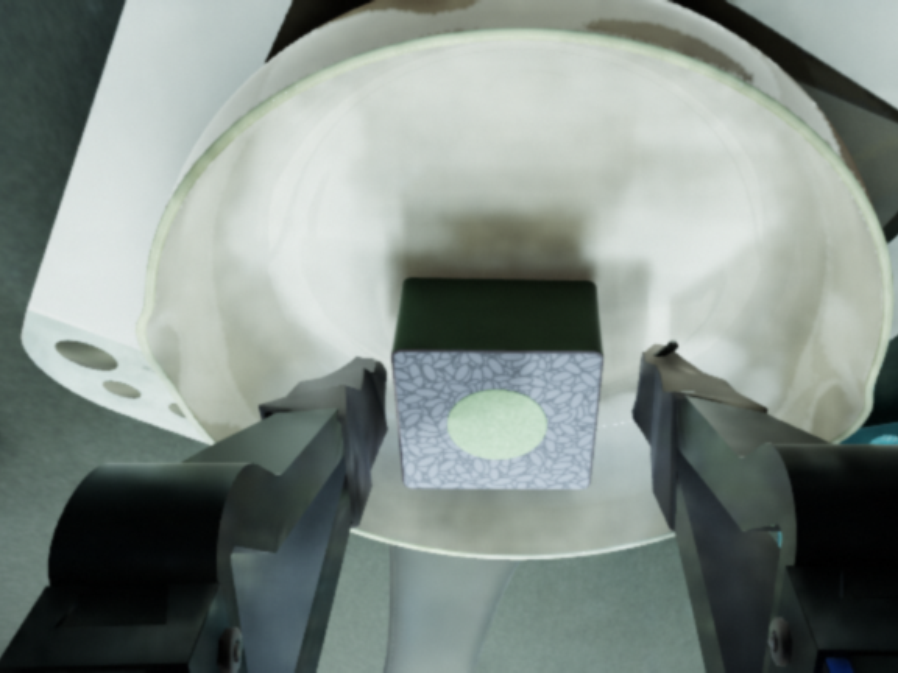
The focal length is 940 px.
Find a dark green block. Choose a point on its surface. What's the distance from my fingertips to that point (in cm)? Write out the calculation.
Where the fingertips would meet: at (511, 383), depth ≈ 18.2 cm
Dark green block: at (498, 376), depth ≈ 16.6 cm
Forward = object depth − fingertip depth = 16.6 − 18.2 = -1.6 cm
Right of the fingertips ≈ -0.2 cm
Down from the fingertips ≈ -0.2 cm
Total distance = √(forward² + right² + down²) = √((-1.6)² + (-0.2)² + (-0.2)²) = 1.6 cm
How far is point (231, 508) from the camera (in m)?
0.11
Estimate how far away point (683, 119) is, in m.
0.15
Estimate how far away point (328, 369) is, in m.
0.19
